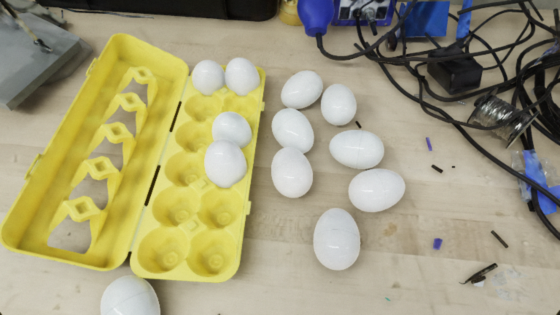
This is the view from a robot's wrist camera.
The white egg at pixel <217, 156> lies at roughly 35.3 cm from the camera.
A string stretched from the yellow egg crate at pixel <168, 235> to the white egg at pixel <217, 156> would measure 9.4 cm.
Going straight from the surface at <389, 249> to the surface at <433, 272> covers 4.6 cm.
From where the picture was taken, the yellow egg crate at pixel <168, 235> is about 35.1 cm away.
The range from the camera to the surface at <389, 249> is 35.7 cm.
Of the surface at <97, 219> and the surface at <191, 6>, the one with the larger depth is the surface at <191, 6>.
